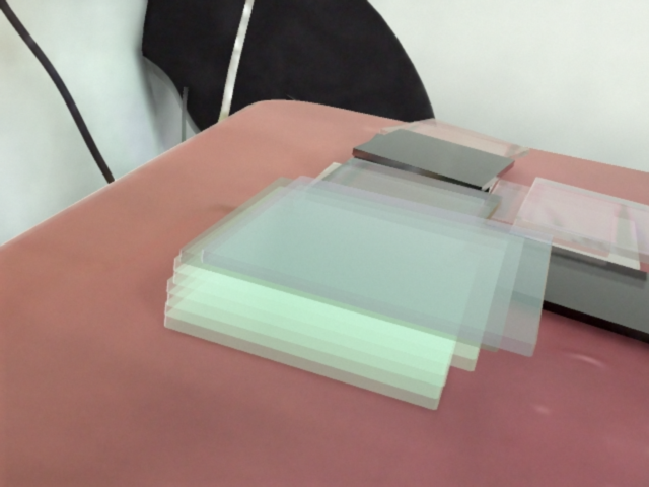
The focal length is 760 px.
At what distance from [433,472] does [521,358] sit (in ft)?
0.190

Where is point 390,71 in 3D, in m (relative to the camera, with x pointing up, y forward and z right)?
(0.329, 1.455, 0.127)

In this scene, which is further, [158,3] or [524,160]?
[158,3]

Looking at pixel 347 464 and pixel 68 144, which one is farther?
pixel 68 144

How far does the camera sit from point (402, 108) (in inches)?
56.49

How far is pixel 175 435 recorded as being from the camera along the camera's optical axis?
0.477 feet

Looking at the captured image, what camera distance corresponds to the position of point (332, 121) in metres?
0.402

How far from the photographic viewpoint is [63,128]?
4.036 feet

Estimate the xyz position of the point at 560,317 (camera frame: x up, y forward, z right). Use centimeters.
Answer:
(-2.1, 22.2, 6.9)

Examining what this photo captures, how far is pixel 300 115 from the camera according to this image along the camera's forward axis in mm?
403

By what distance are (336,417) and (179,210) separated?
0.379 ft

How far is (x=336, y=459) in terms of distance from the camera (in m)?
0.146

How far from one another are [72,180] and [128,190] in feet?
3.618

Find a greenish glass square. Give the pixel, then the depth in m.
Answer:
(232, 283), 0.171 m

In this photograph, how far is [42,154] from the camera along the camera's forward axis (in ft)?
3.892

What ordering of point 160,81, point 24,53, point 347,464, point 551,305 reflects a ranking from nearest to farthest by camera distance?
point 347,464 < point 551,305 < point 24,53 < point 160,81

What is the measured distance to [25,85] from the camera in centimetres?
110.1

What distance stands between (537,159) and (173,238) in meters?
0.232
